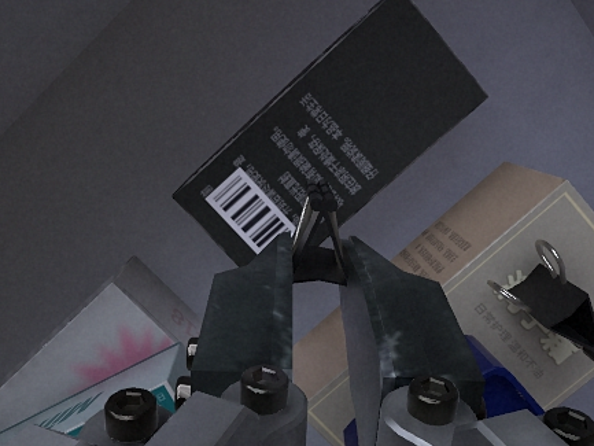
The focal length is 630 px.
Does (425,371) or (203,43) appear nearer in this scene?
(425,371)

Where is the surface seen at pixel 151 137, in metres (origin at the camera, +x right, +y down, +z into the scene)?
(-0.046, -0.027, 0.197)

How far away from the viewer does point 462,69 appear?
16.3 cm

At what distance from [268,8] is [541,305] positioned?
11.5cm

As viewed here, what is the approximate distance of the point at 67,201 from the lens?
200 mm

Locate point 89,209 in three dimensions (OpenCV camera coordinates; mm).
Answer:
(-67, -4, 201)

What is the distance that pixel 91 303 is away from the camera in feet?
0.579

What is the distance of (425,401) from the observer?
0.064 m

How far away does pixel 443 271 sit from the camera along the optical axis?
0.173m

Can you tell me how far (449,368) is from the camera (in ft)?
0.254

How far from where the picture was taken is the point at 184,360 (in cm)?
17.4

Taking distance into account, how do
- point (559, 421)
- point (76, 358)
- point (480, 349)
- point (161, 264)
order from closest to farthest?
point (559, 421) → point (480, 349) → point (76, 358) → point (161, 264)

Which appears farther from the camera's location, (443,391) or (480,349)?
(480,349)

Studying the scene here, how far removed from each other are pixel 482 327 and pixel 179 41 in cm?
12.2

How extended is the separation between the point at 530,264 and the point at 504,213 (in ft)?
0.052

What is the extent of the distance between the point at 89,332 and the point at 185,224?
46 mm

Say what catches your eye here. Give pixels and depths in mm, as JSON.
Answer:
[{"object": "black box", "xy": [377, 73], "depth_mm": 162}, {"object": "white box", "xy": [140, 303], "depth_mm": 180}, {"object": "black binder clip", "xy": [318, 207], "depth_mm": 113}]

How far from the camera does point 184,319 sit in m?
0.197
